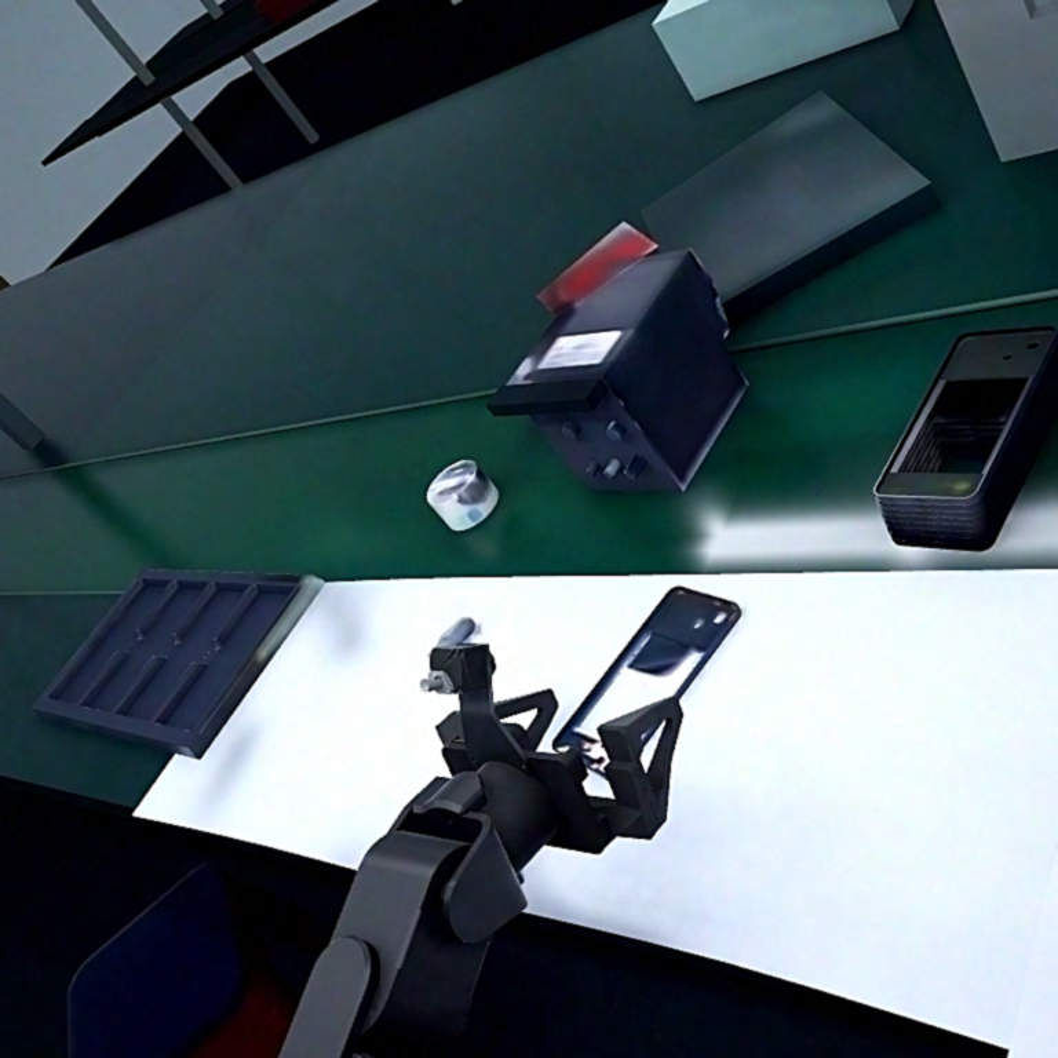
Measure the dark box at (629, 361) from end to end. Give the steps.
Real size ≈ 21.9 cm
Edges: (567, 464), (695, 255)
Size in pixels = √((695 - 567)² + (464 - 255)²) = 245 px
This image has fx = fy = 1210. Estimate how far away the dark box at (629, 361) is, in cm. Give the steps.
Distance from the camera = focal length · real size / size in pixels = 1210 · 21.9 / 245 = 108.2 cm
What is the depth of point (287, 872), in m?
2.22
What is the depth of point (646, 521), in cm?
106.3
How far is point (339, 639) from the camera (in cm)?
121.2
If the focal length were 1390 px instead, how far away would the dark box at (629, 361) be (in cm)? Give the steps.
Distance from the camera = focal length · real size / size in pixels = 1390 · 21.9 / 245 = 124.2 cm
